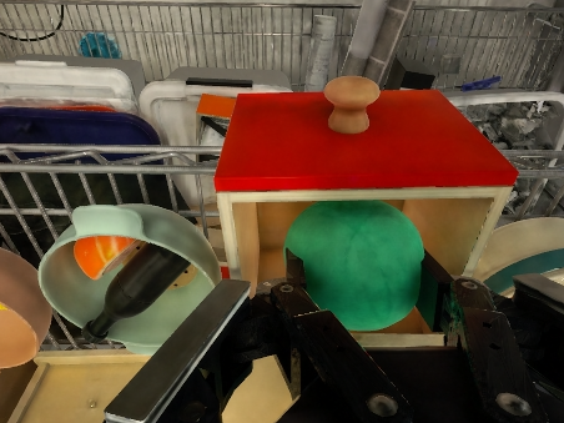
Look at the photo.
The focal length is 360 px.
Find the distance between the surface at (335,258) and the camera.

143 mm

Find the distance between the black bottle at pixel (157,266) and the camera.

234 mm

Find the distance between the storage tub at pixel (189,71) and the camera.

726 mm

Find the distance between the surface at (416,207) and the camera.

224 mm

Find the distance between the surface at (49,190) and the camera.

672 mm

